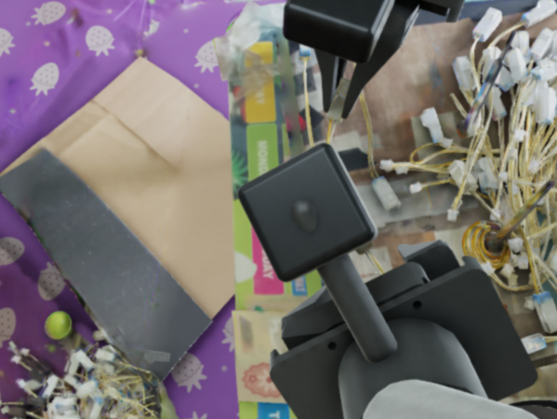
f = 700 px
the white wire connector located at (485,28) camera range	546 millimetres.
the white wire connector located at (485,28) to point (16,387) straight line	626 millimetres.
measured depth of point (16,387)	794 millimetres.
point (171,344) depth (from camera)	769 millimetres.
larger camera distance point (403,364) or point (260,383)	Point (260,383).
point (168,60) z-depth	901 millimetres.
